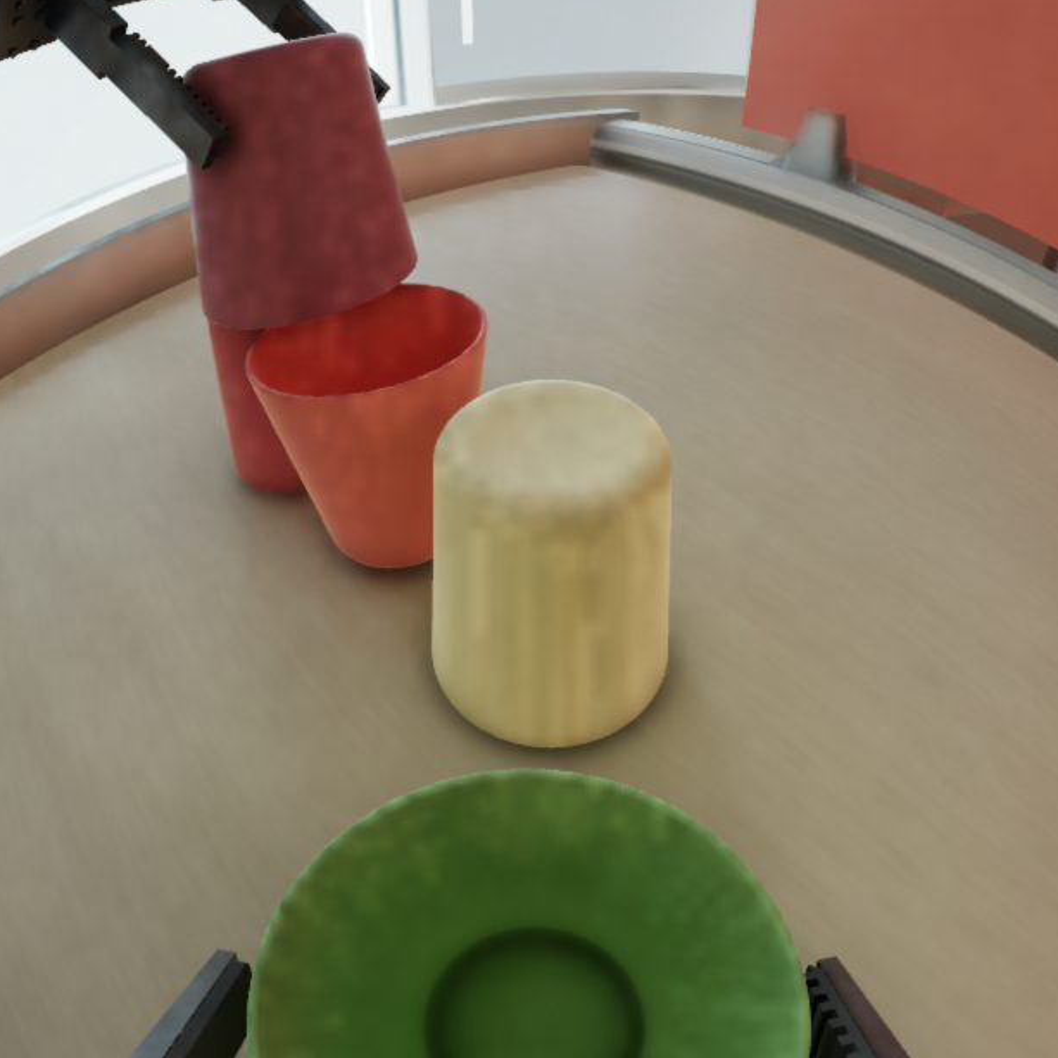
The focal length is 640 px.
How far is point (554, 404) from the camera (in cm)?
15.2
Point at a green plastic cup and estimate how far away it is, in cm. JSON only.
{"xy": [463, 982], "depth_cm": 13.7}
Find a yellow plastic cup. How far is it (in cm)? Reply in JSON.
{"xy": [566, 589], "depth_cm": 14.0}
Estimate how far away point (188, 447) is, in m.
0.28
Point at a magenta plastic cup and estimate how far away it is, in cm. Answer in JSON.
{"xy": [258, 256], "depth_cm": 15.1}
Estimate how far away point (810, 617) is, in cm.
21.4
